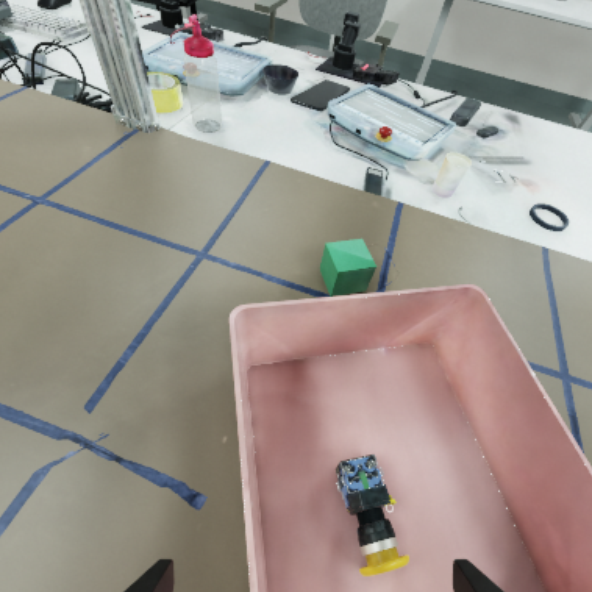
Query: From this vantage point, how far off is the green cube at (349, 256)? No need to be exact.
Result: 40 centimetres
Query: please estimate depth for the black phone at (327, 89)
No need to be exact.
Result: 94 centimetres
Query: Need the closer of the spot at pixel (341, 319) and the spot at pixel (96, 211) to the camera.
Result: the spot at pixel (341, 319)
